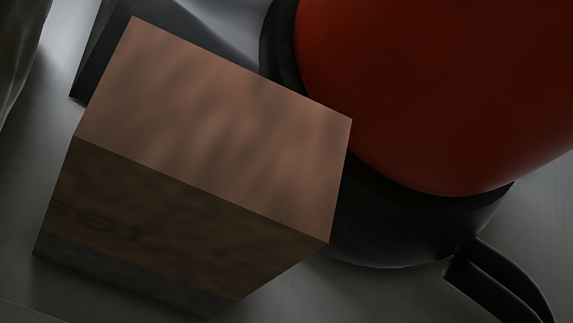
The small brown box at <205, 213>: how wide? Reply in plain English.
Maybe 60 millimetres.
